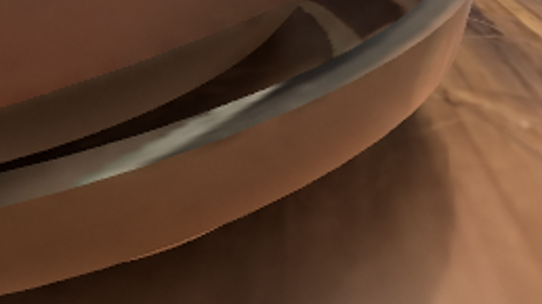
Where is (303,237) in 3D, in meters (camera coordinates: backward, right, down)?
(-0.107, 0.008, 0.023)

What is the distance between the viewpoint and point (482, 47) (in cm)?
19.0

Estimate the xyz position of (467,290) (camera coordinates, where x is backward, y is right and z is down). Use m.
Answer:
(-0.090, 0.042, 0.030)

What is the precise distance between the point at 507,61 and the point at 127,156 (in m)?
0.173

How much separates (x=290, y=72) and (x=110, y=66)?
3.02 inches

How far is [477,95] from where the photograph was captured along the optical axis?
15.7cm

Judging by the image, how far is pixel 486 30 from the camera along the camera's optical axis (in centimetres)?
20.5

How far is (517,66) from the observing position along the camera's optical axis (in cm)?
17.3

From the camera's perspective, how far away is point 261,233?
0.110 m

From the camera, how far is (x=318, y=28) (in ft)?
0.468

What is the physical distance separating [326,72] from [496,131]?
10.0 cm

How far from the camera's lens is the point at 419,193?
0.384 ft

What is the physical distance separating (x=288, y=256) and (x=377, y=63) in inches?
2.27

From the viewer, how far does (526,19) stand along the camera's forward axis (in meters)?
0.209

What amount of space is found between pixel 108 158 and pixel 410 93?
0.050 meters

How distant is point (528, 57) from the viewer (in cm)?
17.8

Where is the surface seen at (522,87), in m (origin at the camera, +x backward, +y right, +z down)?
(-0.159, 0.089, -0.022)
